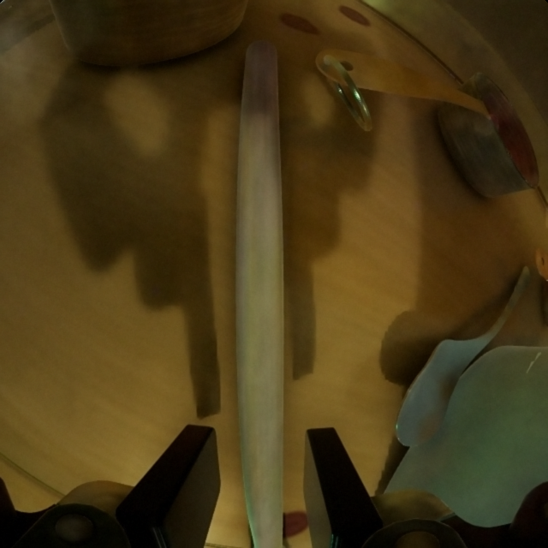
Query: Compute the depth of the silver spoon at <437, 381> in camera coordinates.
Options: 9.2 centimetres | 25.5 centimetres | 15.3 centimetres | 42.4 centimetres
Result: 9.2 centimetres
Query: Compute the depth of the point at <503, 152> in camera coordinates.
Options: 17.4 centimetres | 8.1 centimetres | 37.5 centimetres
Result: 8.1 centimetres
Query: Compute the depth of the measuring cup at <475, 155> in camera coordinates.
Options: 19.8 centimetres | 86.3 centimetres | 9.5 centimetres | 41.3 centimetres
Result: 9.5 centimetres
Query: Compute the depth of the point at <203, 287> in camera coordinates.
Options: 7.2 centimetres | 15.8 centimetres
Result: 7.2 centimetres
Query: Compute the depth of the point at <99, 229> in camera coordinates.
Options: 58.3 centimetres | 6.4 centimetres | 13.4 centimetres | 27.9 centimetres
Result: 6.4 centimetres
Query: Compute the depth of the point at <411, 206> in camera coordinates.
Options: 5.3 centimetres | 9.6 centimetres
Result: 9.6 centimetres
